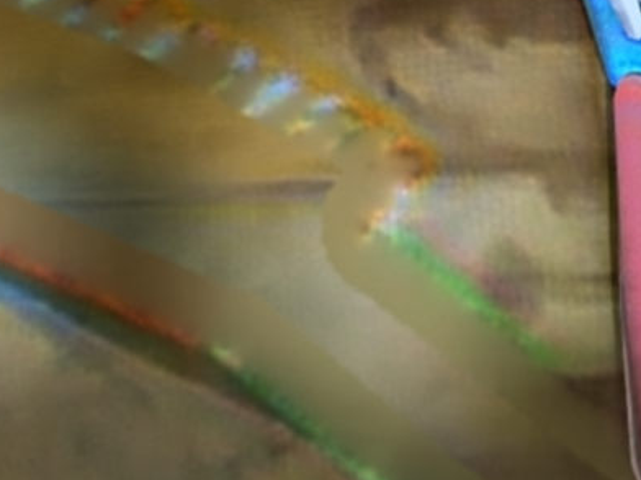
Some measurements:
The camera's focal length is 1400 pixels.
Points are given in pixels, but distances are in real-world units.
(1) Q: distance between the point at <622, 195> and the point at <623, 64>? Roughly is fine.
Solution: They're about 2 cm apart.
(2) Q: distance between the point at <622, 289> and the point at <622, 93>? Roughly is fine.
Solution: They're about 3 cm apart.
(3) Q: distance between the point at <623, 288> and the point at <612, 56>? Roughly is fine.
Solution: They're about 4 cm apart.
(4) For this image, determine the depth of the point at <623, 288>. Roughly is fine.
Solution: That's 20 cm.
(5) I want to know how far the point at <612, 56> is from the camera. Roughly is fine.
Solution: 21 cm.
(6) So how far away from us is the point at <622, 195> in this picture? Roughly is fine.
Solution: About 21 cm.
